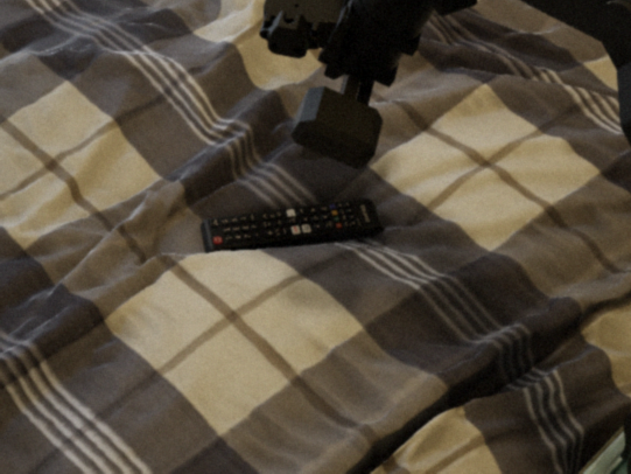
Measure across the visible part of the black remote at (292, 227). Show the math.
Actual span: about 16.9 cm
Edge pixels: (201, 239), (380, 216)
Apparent span = sqrt((380 - 201)^2 + (239 - 216)^2) = 180 px
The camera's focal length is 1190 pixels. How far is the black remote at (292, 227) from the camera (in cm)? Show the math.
Distance from the camera = focal length * actual span / apparent span = 1190 * 16.9 / 180 = 111.7 cm
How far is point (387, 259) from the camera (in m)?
1.085
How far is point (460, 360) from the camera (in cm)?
100.4
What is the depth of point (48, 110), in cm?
118.2
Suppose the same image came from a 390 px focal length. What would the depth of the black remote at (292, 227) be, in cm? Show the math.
Distance from the camera = focal length * actual span / apparent span = 390 * 16.9 / 180 = 36.6 cm
